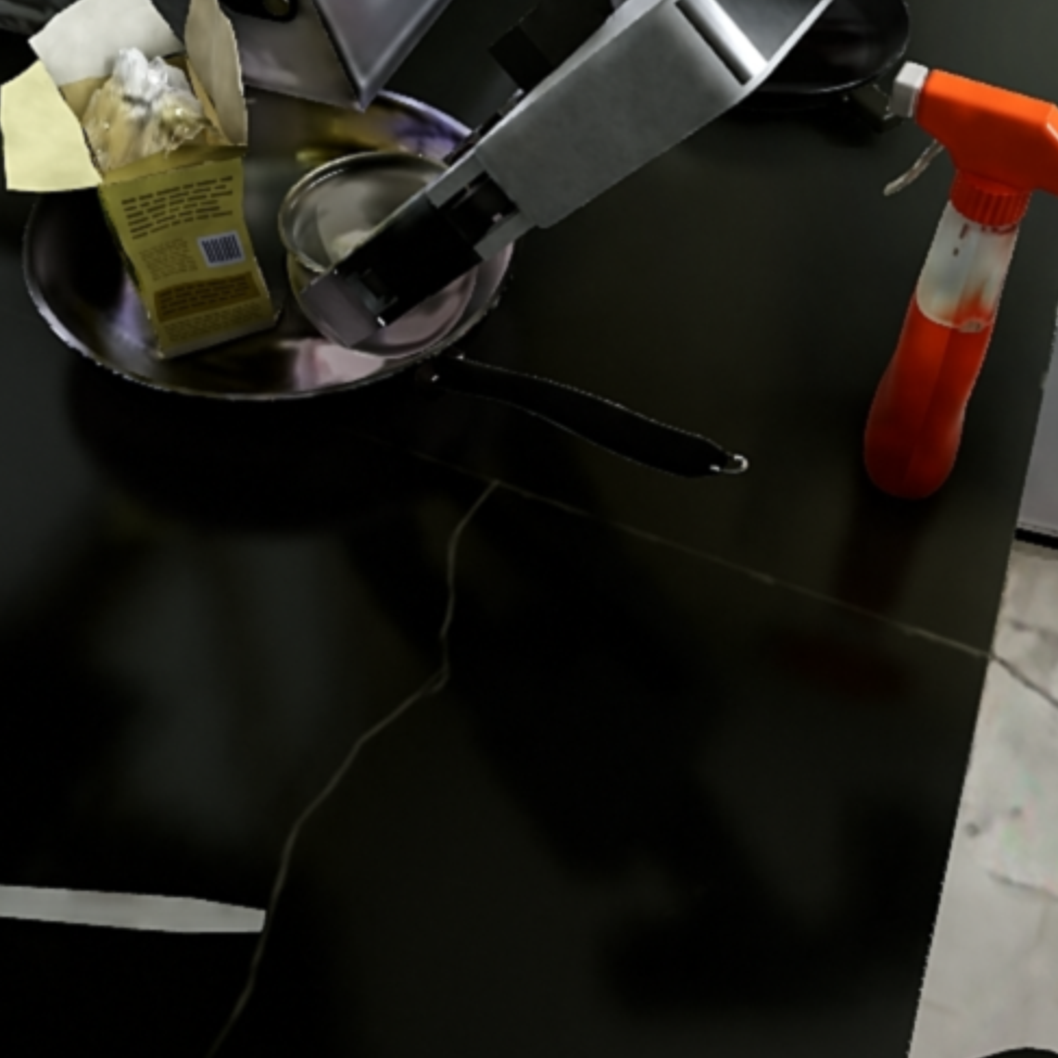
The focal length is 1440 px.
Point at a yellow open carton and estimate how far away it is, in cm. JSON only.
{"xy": [185, 259], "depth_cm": 68.8}
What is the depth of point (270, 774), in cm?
57.3
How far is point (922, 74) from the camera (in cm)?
58.5
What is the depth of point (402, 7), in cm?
83.4
